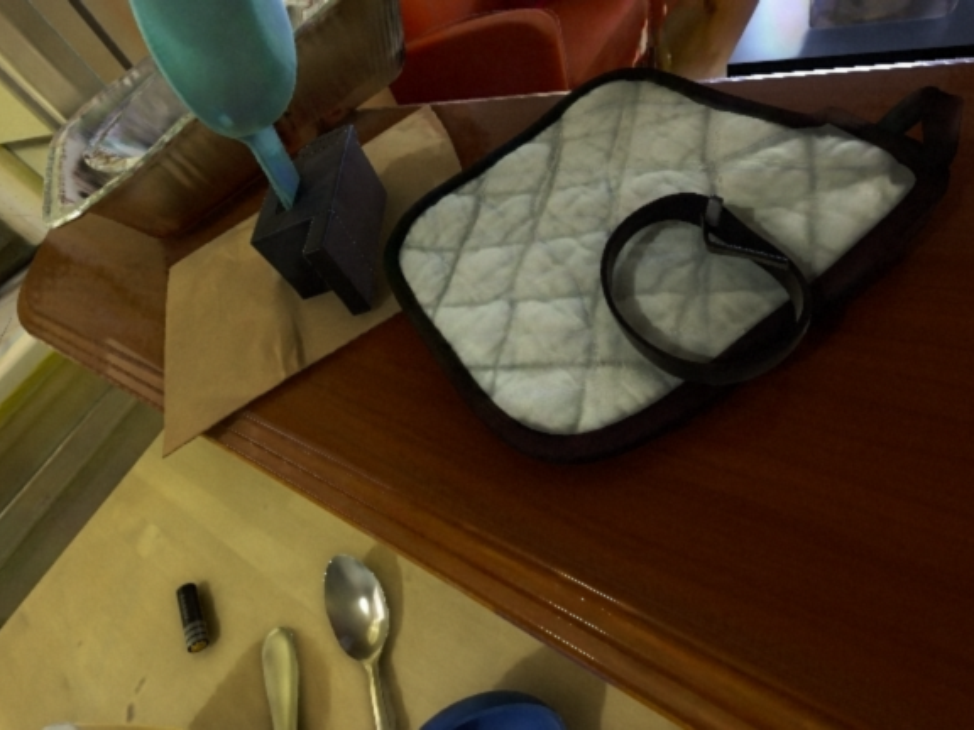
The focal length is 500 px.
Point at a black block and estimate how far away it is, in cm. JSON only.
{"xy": [330, 171], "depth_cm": 24.6}
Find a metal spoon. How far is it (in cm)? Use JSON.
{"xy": [355, 614], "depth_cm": 32.5}
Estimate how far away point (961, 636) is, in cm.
11.1
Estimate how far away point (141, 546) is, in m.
0.436
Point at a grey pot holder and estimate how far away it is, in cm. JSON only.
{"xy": [519, 337], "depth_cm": 18.4}
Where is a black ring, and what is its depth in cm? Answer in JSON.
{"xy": [746, 242], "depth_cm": 15.9}
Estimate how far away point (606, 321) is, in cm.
17.3
